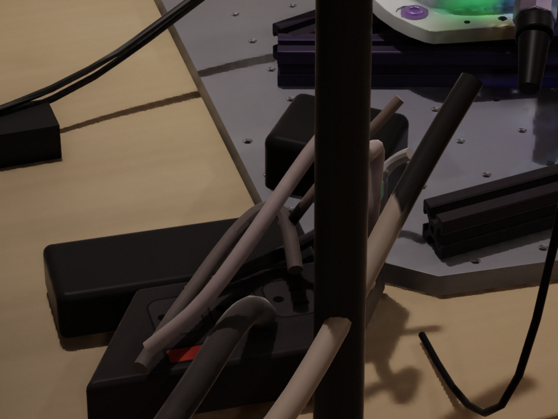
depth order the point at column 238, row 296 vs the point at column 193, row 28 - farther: point at column 193, row 28
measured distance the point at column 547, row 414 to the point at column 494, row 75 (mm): 309
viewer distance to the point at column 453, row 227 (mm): 1083
